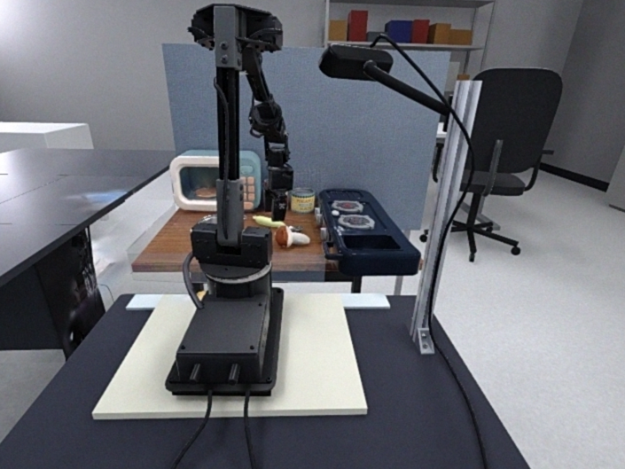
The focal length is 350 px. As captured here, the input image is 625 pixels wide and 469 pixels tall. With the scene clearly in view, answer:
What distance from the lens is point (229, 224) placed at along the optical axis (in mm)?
447

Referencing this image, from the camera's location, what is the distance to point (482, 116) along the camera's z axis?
1951 mm

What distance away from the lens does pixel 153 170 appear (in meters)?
1.18

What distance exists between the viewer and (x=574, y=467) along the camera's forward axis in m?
1.03

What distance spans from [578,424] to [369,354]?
3.796ft

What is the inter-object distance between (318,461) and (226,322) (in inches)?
6.94

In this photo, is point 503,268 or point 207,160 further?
point 503,268

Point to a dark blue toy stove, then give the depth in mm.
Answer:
(354, 219), 812 mm

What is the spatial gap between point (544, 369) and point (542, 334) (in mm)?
245

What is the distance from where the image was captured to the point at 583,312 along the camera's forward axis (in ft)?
5.77

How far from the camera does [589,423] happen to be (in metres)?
1.17

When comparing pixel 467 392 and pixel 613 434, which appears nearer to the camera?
pixel 467 392

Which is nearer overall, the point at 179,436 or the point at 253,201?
the point at 179,436

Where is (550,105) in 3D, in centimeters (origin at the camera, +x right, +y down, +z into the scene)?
(123.5, -67.2, 184.0)

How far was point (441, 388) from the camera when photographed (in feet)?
1.40

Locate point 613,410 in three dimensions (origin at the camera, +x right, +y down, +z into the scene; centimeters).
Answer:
(104.5, 61.5, 121.7)

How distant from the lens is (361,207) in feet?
2.94

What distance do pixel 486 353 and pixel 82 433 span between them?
1.50 meters
